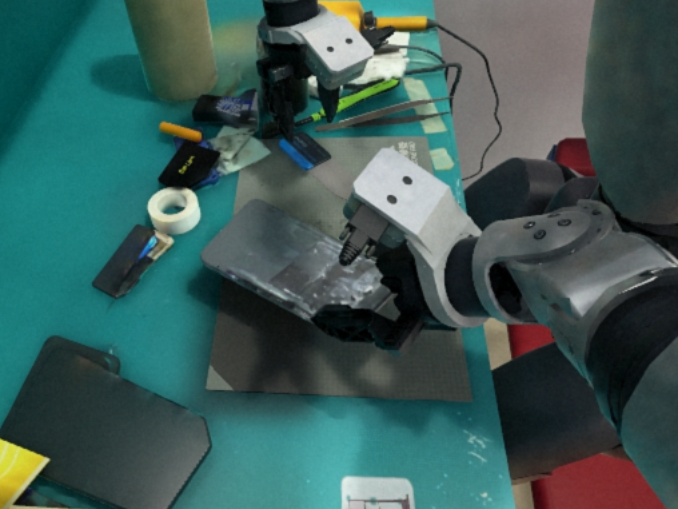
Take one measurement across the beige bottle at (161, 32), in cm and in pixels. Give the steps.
Real size ~ 9.1 cm
Endpoints: (133, 37), (209, 25)
Apparent size = sqrt((209 - 133)**2 + (37 - 25)**2) = 77 px
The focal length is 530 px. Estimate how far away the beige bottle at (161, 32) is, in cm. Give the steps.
Depth = focal length * real size / apparent size = 530 * 9.1 / 77 = 62.6 cm
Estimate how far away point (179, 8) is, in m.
0.591
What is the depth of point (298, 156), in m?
0.596
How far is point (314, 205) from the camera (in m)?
0.553
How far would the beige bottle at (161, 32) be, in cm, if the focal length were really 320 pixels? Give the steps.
Depth = focal length * real size / apparent size = 320 * 9.1 / 77 = 37.8 cm
